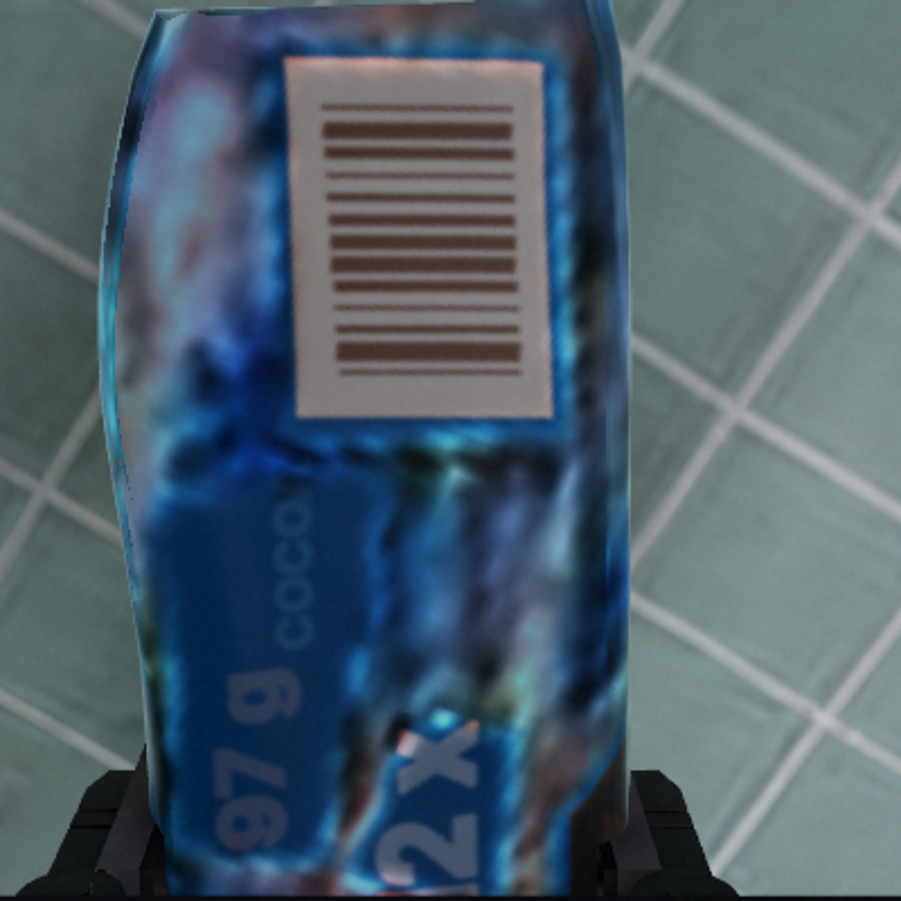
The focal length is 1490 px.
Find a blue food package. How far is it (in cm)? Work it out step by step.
Pixel: (366, 228)
Edges: (105, 448), (630, 448)
Apparent size = 630 − 105 = 525 px
Actual size ≈ 5.7 cm
Distance from the camera = focal length × actual size / apparent size = 1490 × 5.7 / 525 = 16.2 cm
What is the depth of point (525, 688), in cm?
16.7
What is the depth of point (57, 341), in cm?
25.4
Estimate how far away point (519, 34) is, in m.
0.149
